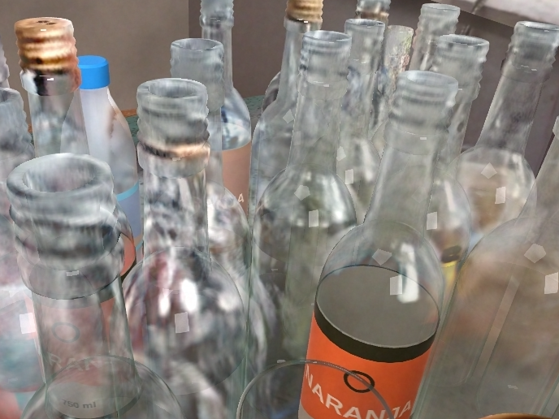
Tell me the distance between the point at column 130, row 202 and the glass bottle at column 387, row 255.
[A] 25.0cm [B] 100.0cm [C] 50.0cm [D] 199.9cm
A
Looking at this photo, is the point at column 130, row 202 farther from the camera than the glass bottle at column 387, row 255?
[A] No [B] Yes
B
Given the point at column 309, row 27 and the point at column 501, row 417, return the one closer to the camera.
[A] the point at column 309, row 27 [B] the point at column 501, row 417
B
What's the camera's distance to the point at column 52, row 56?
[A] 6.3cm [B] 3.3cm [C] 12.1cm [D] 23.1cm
D
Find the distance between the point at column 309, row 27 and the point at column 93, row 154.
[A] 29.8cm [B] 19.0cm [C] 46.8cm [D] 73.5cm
B
